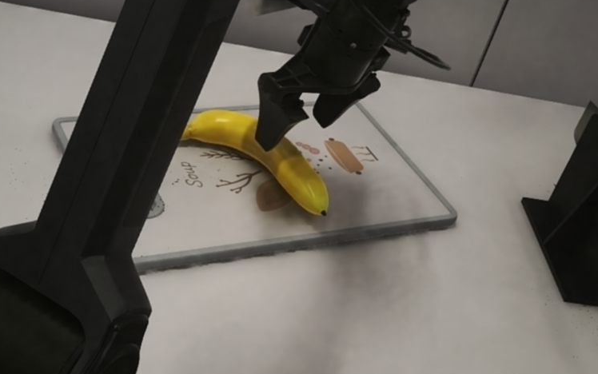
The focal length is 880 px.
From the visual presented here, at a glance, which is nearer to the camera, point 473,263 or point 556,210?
point 473,263

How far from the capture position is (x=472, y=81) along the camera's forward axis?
3.863 ft

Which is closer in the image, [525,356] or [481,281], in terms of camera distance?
[525,356]

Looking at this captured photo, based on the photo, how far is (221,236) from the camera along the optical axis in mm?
789

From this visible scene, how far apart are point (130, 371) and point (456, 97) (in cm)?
76.4

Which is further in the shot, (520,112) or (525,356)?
(520,112)

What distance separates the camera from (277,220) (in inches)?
32.56

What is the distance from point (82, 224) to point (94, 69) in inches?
23.62

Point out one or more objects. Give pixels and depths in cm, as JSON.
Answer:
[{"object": "yellow banana", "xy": [305, 186], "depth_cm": 82.4}, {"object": "black knife stand", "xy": [594, 228], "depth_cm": 87.2}]

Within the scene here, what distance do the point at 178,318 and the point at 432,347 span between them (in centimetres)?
21.8

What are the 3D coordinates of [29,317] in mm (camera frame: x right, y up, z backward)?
(-135, -65, -435)

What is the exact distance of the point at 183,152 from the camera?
2.891ft

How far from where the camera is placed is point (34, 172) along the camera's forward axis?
2.683ft

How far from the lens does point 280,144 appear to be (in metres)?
0.867

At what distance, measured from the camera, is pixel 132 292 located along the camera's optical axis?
0.442 metres

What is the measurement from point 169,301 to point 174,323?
0.025 metres

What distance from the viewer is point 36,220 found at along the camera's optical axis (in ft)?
1.461

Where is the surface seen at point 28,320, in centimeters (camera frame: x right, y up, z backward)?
(-13.5, -6.7, -43.4)
